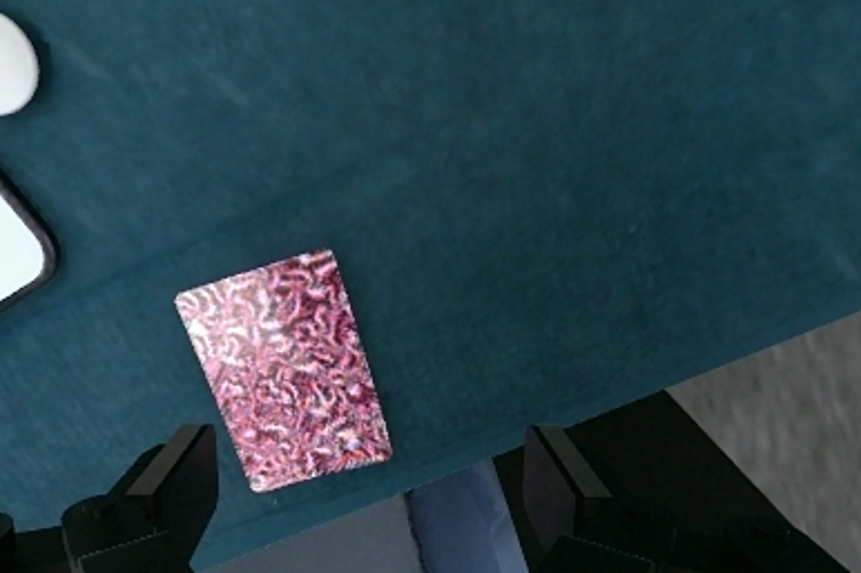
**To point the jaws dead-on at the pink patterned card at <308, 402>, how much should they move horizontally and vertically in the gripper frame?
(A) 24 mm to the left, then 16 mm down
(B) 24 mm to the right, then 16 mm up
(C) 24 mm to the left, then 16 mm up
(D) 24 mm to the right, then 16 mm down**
A

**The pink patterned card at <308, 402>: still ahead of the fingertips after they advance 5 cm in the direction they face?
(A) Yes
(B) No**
A

